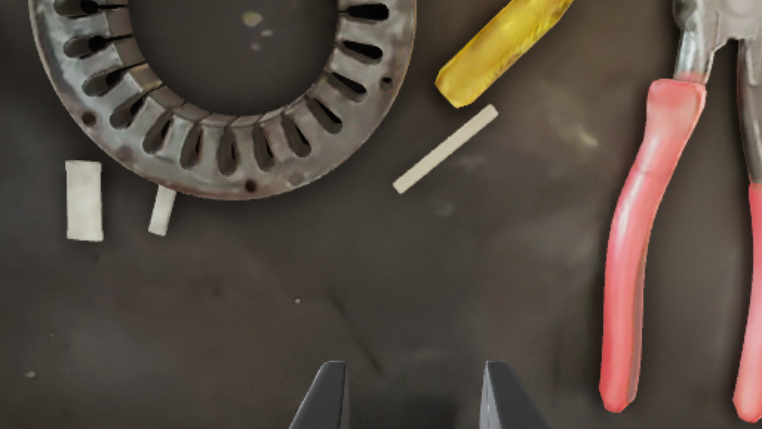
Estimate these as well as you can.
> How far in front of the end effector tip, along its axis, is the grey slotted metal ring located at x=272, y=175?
177 millimeters
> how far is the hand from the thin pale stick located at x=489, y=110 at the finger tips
228 millimeters
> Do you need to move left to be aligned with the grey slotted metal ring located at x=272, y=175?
yep
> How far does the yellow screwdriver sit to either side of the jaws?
51 millimeters right
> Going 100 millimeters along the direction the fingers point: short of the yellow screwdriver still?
yep
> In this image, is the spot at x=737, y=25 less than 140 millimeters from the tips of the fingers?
nope
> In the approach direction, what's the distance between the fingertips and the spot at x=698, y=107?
197 millimeters
